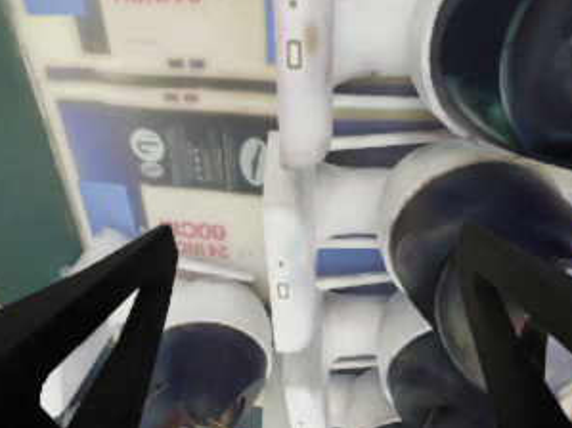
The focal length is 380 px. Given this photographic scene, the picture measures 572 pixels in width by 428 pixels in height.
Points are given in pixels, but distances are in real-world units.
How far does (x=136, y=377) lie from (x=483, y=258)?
0.10 meters

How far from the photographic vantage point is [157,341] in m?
0.11

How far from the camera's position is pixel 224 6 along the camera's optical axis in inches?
10.70

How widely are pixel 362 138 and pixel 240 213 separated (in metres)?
0.14

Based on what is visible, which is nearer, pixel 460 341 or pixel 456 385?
pixel 460 341

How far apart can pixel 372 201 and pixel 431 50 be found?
0.376 ft

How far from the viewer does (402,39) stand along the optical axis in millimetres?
216

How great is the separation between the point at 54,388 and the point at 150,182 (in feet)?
0.59

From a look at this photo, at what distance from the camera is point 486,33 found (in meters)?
0.16

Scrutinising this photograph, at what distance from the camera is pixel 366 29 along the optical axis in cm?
21.7

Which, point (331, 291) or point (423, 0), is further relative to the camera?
point (331, 291)

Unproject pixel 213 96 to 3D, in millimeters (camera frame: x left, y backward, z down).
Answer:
(57, -306, -97)

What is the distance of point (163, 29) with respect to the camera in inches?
11.32

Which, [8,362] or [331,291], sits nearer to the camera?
[8,362]

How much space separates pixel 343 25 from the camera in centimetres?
21.4

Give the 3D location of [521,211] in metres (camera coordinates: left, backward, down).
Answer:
(-0.113, -0.179, -0.002)

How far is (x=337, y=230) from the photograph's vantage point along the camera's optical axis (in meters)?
0.29
